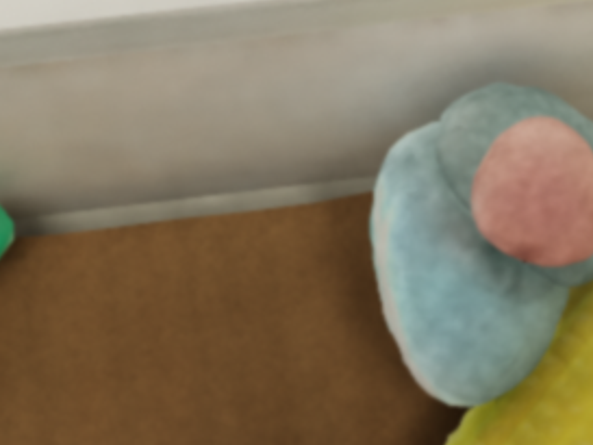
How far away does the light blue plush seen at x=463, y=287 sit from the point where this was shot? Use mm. 222
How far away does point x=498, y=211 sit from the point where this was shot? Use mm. 213
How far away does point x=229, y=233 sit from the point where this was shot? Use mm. 269
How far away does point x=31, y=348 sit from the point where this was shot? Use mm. 260
